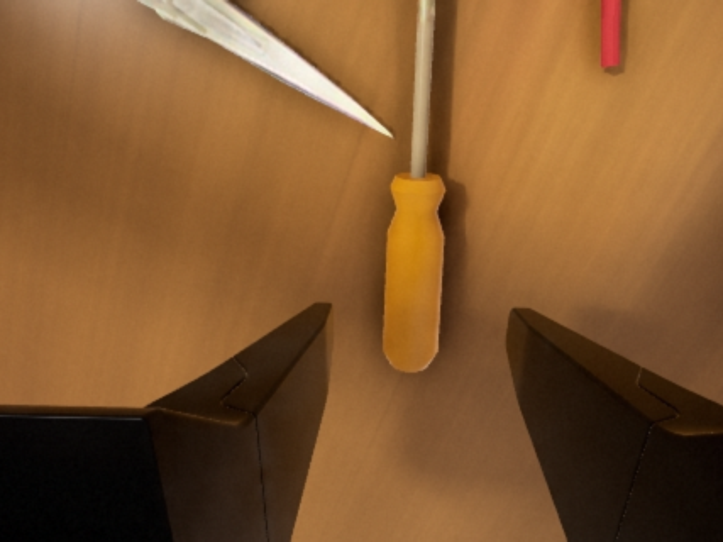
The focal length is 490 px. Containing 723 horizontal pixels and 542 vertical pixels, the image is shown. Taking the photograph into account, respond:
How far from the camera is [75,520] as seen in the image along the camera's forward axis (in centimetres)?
4.3

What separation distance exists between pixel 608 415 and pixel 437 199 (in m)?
0.071

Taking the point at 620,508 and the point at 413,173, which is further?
the point at 413,173

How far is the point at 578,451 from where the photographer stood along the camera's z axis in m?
0.078

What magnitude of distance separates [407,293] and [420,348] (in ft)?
0.057

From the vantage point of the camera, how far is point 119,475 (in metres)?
0.041

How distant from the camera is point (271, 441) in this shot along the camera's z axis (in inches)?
2.74

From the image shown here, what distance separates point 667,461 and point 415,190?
0.082 m

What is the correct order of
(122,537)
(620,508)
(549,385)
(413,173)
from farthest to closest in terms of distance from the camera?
1. (413,173)
2. (549,385)
3. (620,508)
4. (122,537)

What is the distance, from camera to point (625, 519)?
0.066 metres

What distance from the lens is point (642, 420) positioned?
6.2cm

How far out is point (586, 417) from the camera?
7.5 centimetres

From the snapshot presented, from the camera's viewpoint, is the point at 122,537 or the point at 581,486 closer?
the point at 122,537

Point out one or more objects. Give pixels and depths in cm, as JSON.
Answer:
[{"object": "scissors", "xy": [275, 51], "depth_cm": 12.1}, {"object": "screwdriver", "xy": [407, 337], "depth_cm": 13.8}, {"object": "red wire", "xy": [607, 22], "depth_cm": 11.5}]

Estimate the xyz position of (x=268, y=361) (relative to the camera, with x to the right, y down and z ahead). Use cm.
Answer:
(-1.5, 1.4, 7.8)

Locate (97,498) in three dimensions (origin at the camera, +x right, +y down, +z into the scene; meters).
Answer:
(-0.022, 0.019, 0.042)

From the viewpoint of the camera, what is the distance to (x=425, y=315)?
0.446 ft
